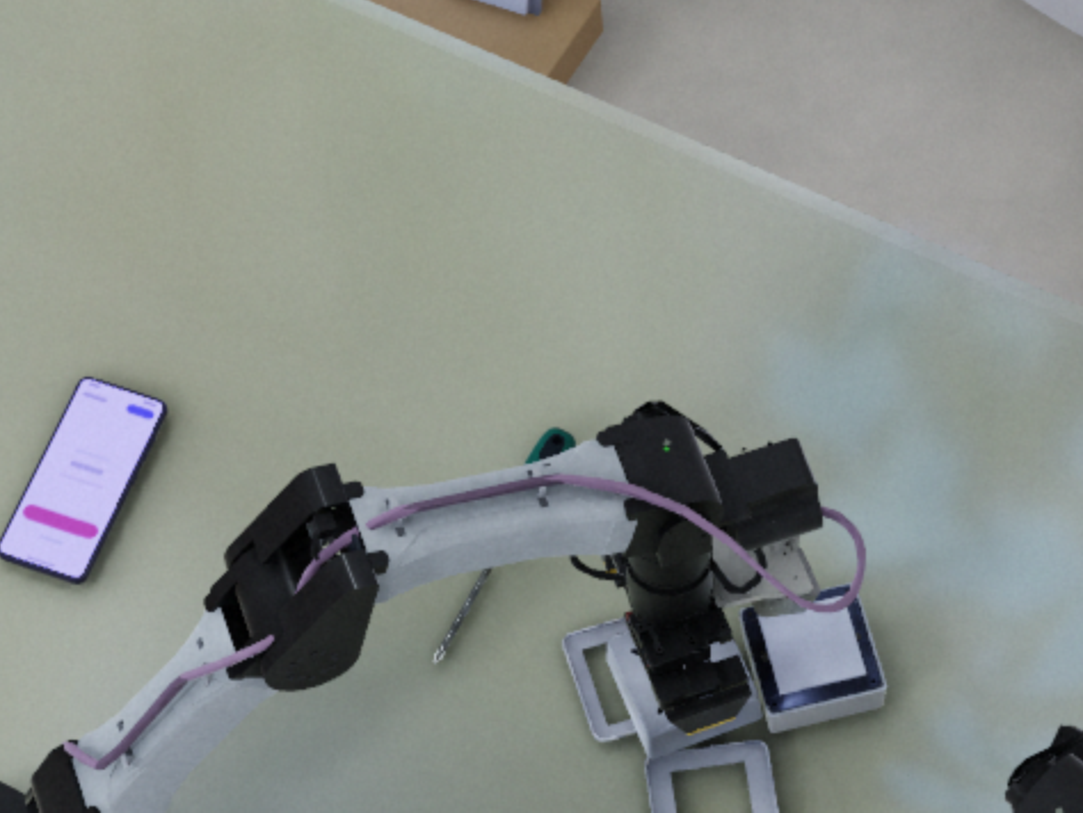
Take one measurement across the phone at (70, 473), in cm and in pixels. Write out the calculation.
Actual size ~ 7.4 cm
Endpoints: (40, 459), (125, 501)
Size in the image = sqrt((125 - 40)**2 + (501 - 459)**2) = 95 px
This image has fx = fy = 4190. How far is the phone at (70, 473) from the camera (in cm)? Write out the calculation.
Depth = focal length * actual size / size in the image = 4190 * 7.4 / 95 = 326.4 cm
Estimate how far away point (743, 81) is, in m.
4.12
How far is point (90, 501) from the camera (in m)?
3.06
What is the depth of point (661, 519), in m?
2.66
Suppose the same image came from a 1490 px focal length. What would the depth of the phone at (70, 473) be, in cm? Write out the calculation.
Depth = focal length * actual size / size in the image = 1490 * 7.4 / 95 = 116.1 cm
